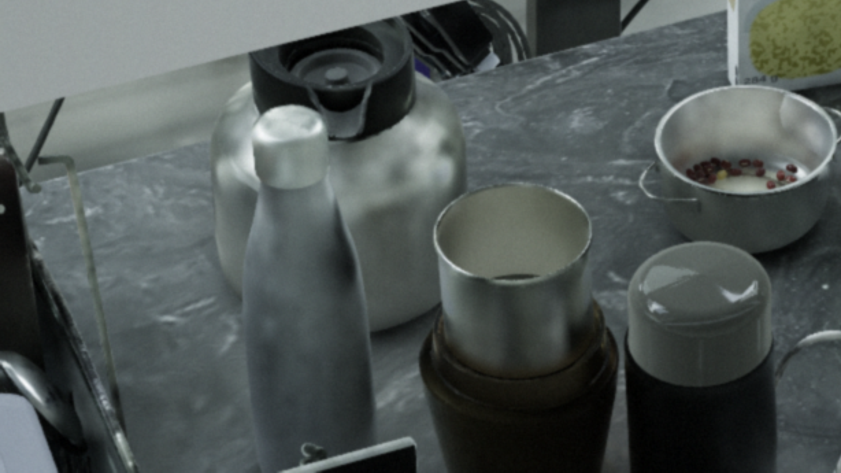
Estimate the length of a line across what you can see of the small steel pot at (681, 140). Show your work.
True size ~ 11.7 cm
Edge pixels: (654, 138), (827, 193)
Size in pixels = sqrt((827 - 654)**2 + (193 - 138)**2) = 182 px
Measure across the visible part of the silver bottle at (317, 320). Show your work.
True size ~ 7.0 cm
Edge pixels: (243, 328), (368, 316)
Size in pixels = sqrt((368 - 243)**2 + (328 - 316)**2) = 126 px
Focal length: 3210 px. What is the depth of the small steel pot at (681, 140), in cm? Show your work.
Depth = focal length * true size / size in pixels = 3210 * 11.7 / 182 = 206.4 cm
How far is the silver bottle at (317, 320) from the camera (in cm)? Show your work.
Depth = focal length * true size / size in pixels = 3210 * 7.0 / 126 = 178.3 cm
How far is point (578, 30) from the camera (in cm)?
266.3
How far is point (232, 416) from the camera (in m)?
1.95
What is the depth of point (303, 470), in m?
1.54
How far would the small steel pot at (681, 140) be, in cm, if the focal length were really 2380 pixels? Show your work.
Depth = focal length * true size / size in pixels = 2380 * 11.7 / 182 = 153.0 cm
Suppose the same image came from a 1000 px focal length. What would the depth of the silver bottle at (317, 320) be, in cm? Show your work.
Depth = focal length * true size / size in pixels = 1000 * 7.0 / 126 = 55.6 cm
